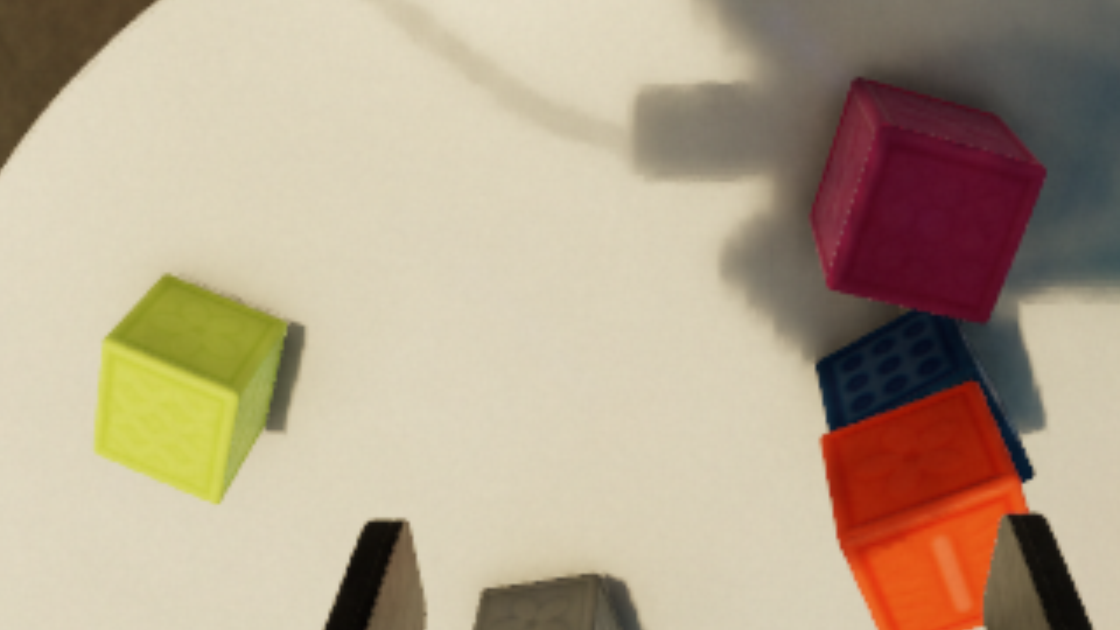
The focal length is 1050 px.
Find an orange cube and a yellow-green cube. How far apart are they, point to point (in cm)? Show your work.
Orange cube: pixel (918, 456), depth ≈ 29.9 cm
Yellow-green cube: pixel (211, 404), depth ≈ 32.7 cm
Offset in the image plane ≈ 23.0 cm
Depth offset = 32.7 − 29.9 = 2.8 cm
Distance = √(offset in the image plane² + depth offset²) = √(23.0² + 2.8²) = 23.2 cm
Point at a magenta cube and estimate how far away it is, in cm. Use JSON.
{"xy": [904, 229], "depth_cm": 30.1}
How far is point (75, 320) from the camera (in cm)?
37.6
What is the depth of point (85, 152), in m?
0.347
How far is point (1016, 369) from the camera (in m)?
0.384
